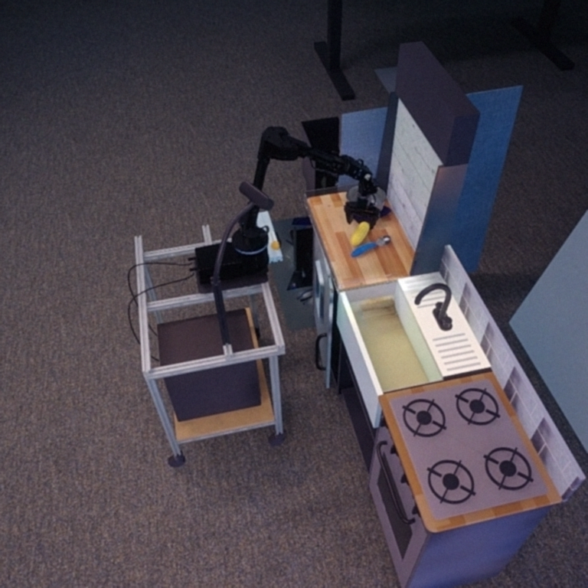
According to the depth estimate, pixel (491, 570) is 1.48 meters from the camera.
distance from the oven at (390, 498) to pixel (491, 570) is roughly 0.32 meters
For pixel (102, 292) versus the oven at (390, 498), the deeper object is pixel (102, 292).
